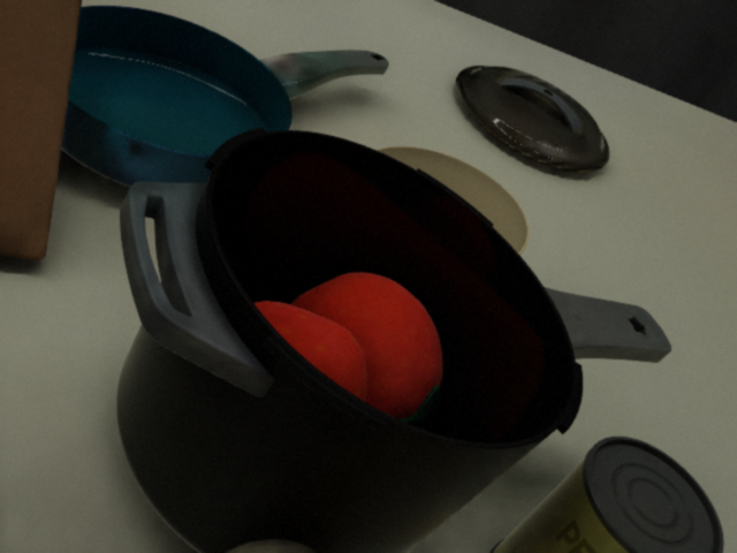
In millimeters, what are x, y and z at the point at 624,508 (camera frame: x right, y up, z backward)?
(70, -64, -219)

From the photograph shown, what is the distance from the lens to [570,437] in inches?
12.83

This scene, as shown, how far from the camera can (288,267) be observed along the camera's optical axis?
276mm

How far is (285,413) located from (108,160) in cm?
18.2

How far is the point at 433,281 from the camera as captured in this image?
0.27m

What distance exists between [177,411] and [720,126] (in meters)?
0.61

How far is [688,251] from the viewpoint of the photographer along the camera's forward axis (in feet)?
1.59

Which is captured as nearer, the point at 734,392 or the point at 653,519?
the point at 653,519

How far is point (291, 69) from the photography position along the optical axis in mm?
406

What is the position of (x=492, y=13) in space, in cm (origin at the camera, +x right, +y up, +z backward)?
(18.0, 38.3, -116.6)

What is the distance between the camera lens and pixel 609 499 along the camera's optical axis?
22.0 centimetres

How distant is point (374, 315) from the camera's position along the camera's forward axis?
0.796ft

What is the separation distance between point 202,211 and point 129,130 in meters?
0.18

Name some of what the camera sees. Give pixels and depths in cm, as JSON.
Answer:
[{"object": "black pot", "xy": [251, 438], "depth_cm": 18.2}, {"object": "glass pot lid", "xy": [556, 129], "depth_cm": 50.5}]

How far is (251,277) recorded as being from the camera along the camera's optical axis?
273mm

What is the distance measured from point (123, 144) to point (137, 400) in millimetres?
134

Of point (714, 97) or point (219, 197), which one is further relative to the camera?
point (714, 97)

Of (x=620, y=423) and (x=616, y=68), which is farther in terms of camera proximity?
(x=616, y=68)
